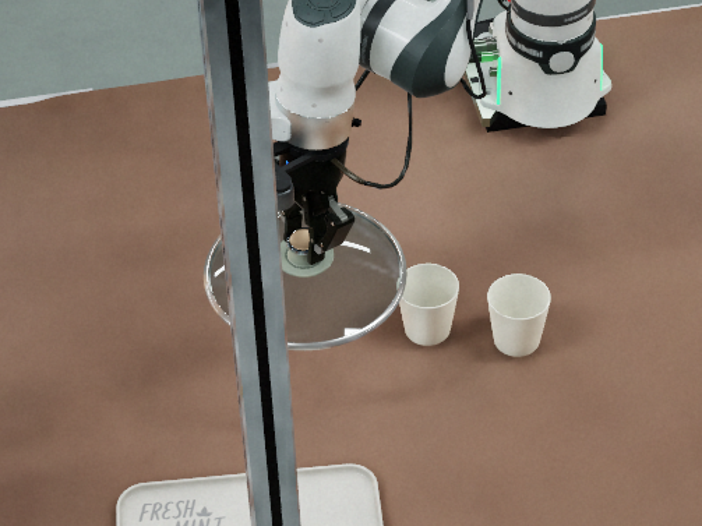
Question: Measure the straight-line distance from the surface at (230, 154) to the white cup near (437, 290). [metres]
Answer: About 1.1 m

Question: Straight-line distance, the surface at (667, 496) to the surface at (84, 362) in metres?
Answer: About 0.7 m

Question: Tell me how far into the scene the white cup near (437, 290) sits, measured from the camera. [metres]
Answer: About 2.4 m

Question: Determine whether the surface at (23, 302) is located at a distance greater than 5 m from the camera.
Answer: No

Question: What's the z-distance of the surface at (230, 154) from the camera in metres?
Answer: About 1.3 m

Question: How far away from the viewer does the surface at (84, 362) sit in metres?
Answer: About 2.4 m

